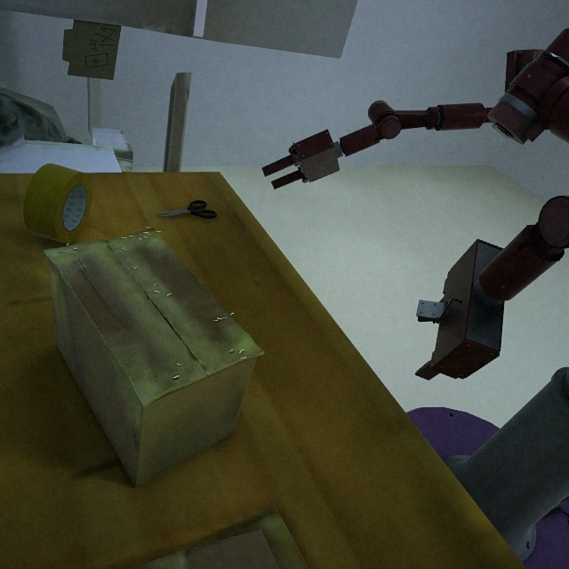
Query: Measure the spot at [95, 79] to the yellow packing tape roll at [44, 203], straight line. I need it in cm. A rough figure will do.
Result: 124 centimeters
Query: Measure the spot at [556, 500] to the spot at [132, 107], straight line. I need it in cm. A rough figure will do.
Result: 236 centimeters
Query: Measure the black handled scissors at [194, 209] to the cardboard box at [143, 359], straight line. I need it in cm. A rough figure will do.
Result: 57 centimeters
Query: Measure the spot at [40, 52] to the spot at [147, 89], straight line. I need it in cm. A rough figure will do.
Result: 49 centimeters
Query: Measure the spot at [63, 196] to the spot at [76, 348], straight line. I need it in cm. A rough figure will do.
Result: 29 centimeters
Query: Could you estimate how far the black handled scissors at [194, 209] is from the camera? I need it in cm. A rough figure will do.
Result: 95 centimeters
Query: Tell me the distance from the viewpoint to the yellow packing tape roll at [44, 203]. I need it in cm. A rough figure will do.
Result: 70 centimeters
